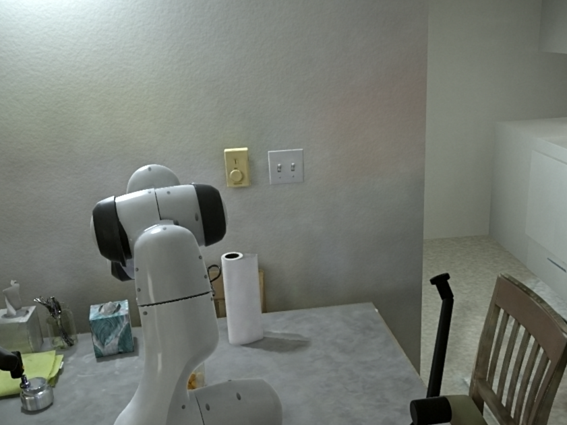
[request] At what distance from the camera does the clear glass jar at pixel (62, 337) appear?
[A] 1.0m
[B] 3.4m
[C] 6.5m
[D] 1.8m
[reply] [D]
[request] farther from camera: the teal tissue box at pixel (106, 341) than the silver round jar at pixel (40, 399)?
[A] Yes
[B] No
[reply] [A]
[request] Quick one: the spot at pixel (269, 392) nearer the lens than the white paper towel roll at pixel (238, 287)?
[A] Yes
[B] No
[reply] [A]
[request] Range to the spot at pixel (390, 422)?
[A] 1.4m
[B] 0.9m
[C] 2.2m
[reply] [A]
[request] So how far away from us is the spot at pixel (87, 423) in this picture?
[A] 0.9m
[B] 0.5m
[C] 1.5m
[reply] [C]
[request] Which is closest to the camera between the spot at pixel (224, 262) and the spot at pixel (131, 182)?
[A] the spot at pixel (131, 182)
[B] the spot at pixel (224, 262)
[reply] [A]
[request] Give an estimate of the distance between the silver round jar at pixel (40, 399) and the teal tissue box at pixel (106, 341).
[A] 0.1m
[B] 0.5m
[C] 0.2m
[D] 0.3m
[reply] [D]
[request] How far away from the viewer does the spot at pixel (147, 270) sit?
[A] 0.8m
[B] 1.7m
[reply] [A]
